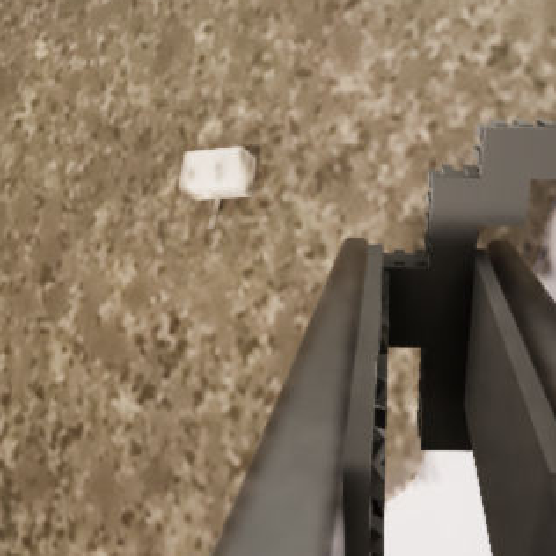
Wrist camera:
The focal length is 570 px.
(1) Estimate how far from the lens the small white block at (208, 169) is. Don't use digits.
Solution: two hundred twenty millimetres
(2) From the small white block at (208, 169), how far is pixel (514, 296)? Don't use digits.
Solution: one hundred sixty-nine millimetres
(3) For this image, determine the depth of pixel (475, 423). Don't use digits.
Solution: seventy-three millimetres
